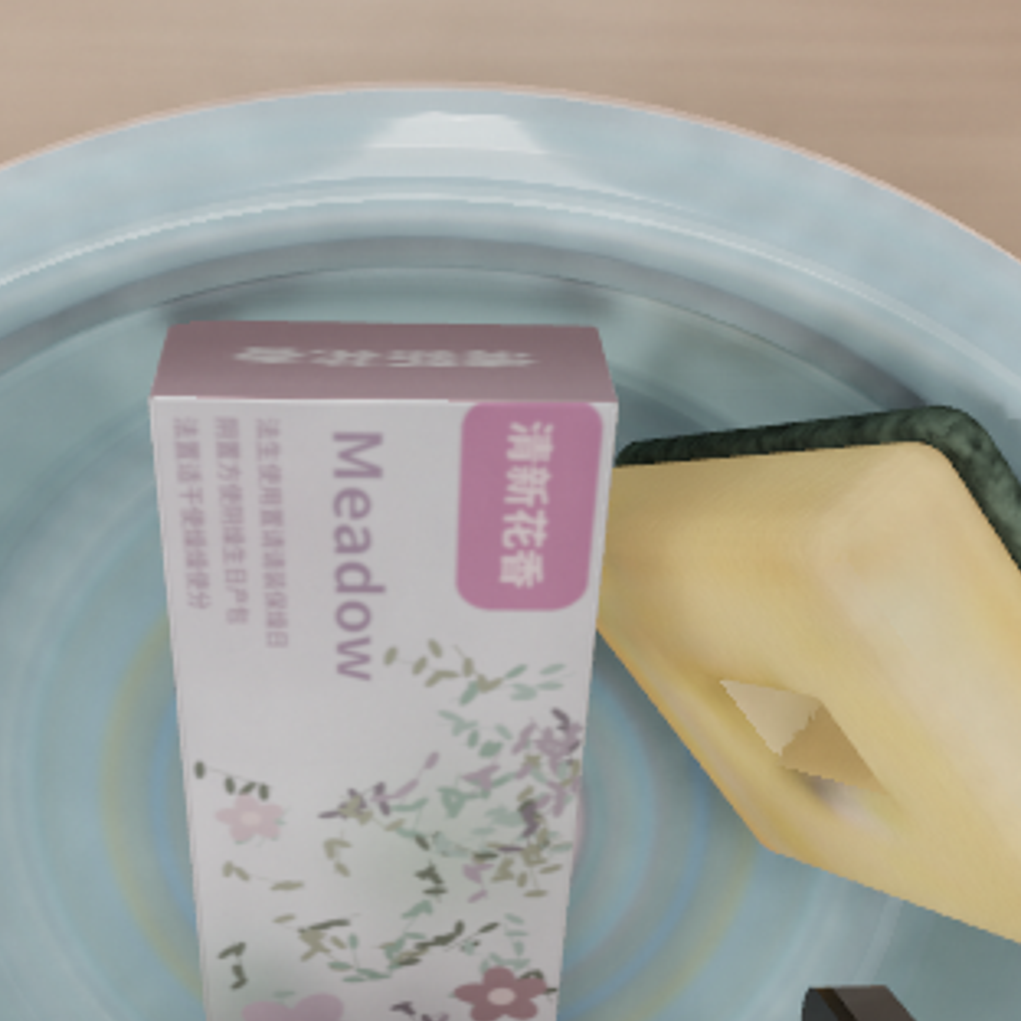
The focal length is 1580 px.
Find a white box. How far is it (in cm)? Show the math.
Position in the image: (364, 665)
Edges: (173, 676), (585, 717)
Apparent size = sqrt((585 - 173)^2 + (717 - 676)^2) = 414 px
Real size: about 5.1 cm
Depth = focal length * real size / apparent size = 1580 * 5.1 / 414 = 19.5 cm
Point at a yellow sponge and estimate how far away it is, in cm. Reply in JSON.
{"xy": [757, 557], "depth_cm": 16.9}
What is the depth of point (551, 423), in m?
0.17
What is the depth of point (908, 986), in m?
0.26
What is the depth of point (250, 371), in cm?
17.6
